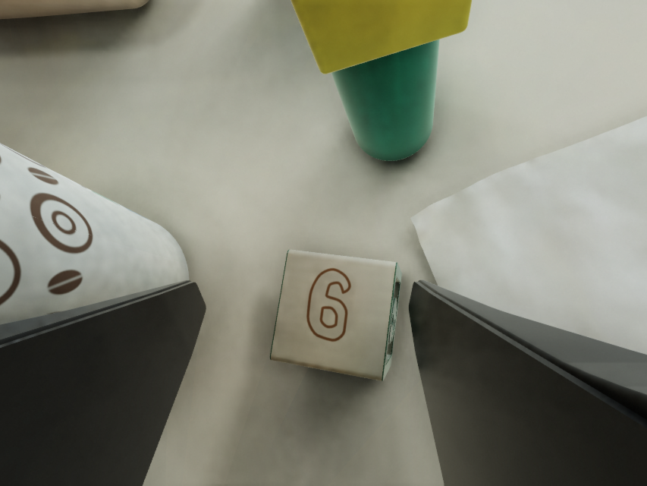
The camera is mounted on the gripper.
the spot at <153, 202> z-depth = 0.154 m
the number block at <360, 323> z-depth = 0.095 m
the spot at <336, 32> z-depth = 0.065 m
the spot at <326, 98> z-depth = 0.143 m
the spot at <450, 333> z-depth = 0.065 m
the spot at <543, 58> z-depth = 0.126 m
